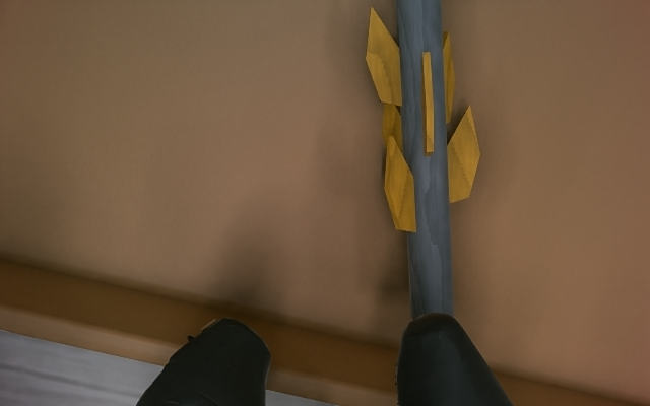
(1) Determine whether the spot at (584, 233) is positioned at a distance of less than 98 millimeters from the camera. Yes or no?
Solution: no
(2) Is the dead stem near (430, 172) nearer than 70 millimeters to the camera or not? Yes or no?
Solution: no
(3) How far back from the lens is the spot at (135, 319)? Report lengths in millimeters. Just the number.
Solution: 167
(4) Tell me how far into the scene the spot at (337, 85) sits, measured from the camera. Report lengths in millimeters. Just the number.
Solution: 173
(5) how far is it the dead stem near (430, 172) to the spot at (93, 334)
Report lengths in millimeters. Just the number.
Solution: 87
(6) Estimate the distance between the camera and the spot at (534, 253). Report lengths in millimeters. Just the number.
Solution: 182
